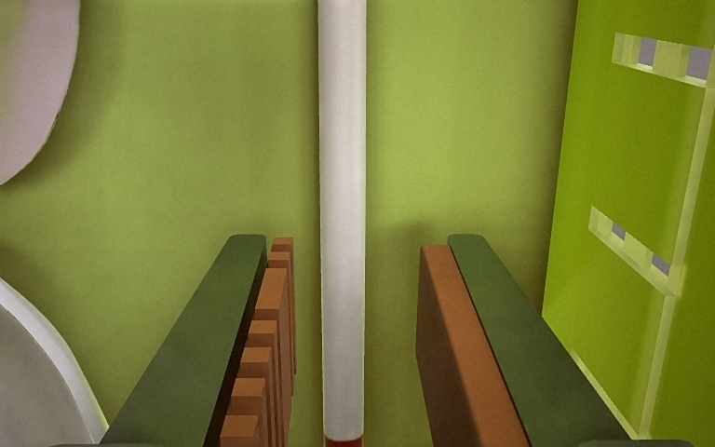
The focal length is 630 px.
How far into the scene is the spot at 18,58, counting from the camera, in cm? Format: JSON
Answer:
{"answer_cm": 7.4}
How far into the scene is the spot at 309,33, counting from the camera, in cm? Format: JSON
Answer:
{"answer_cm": 7.8}
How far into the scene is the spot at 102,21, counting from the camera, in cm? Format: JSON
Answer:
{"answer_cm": 7.7}
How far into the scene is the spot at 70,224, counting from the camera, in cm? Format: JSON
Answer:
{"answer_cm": 8.7}
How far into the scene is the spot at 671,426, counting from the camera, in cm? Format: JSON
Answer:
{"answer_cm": 6.3}
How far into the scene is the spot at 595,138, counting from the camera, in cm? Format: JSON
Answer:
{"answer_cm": 7.5}
